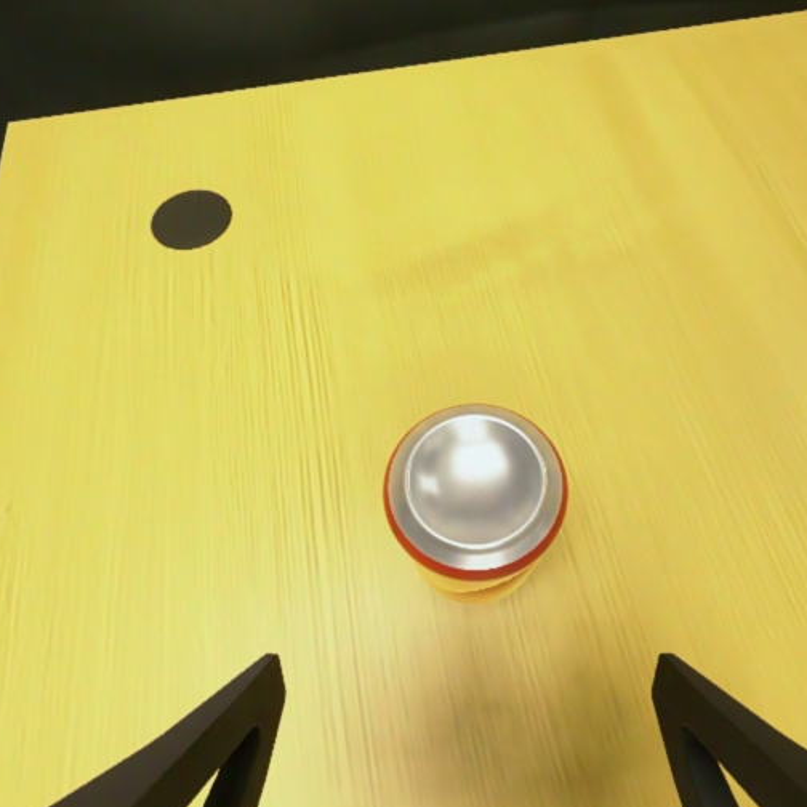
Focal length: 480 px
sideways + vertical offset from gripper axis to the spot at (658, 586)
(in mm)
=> The sideways and vertical offset from the gripper's axis to the spot at (658, 586) is 105 mm to the right and 73 mm down.
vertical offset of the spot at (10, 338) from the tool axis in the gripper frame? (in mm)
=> In the gripper's own frame, the vertical correction needed to align with the spot at (10, 338) is 39 mm up.
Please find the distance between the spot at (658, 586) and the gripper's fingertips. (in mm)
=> Straight-line range from the fingertips to the spot at (658, 586): 178 mm.
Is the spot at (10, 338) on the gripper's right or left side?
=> For alignment with the spot at (10, 338), the direction of travel is left.
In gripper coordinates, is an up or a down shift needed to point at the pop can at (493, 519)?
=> In the gripper frame, pointing straight at the pop can at (493, 519) requires the gripper to move up.
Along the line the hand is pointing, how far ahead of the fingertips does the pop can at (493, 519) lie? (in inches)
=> Counting only the direction the gripper points, the pop can at (493, 519) is ahead of the jaw tips by 2.1 in.
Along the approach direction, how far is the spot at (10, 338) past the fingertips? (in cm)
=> The approach-axis offset between the TCP and the spot at (10, 338) is 23.9 cm.
